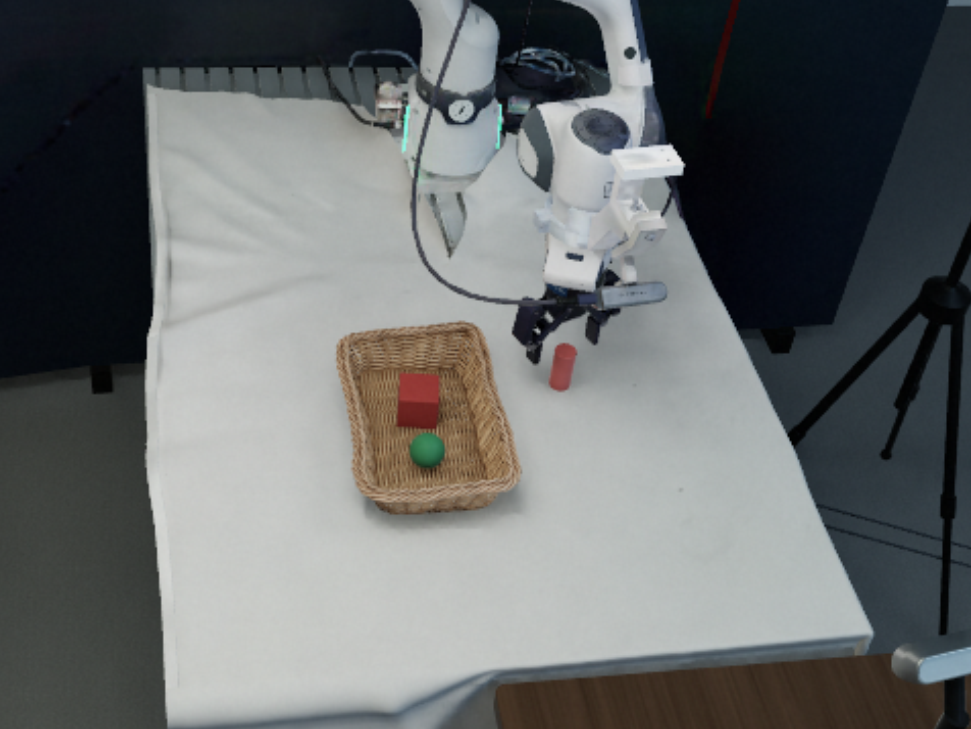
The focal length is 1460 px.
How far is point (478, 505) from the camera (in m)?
1.75
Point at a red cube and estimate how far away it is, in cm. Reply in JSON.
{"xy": [419, 386], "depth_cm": 181.4}
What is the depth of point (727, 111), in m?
2.71
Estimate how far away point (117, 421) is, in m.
2.84
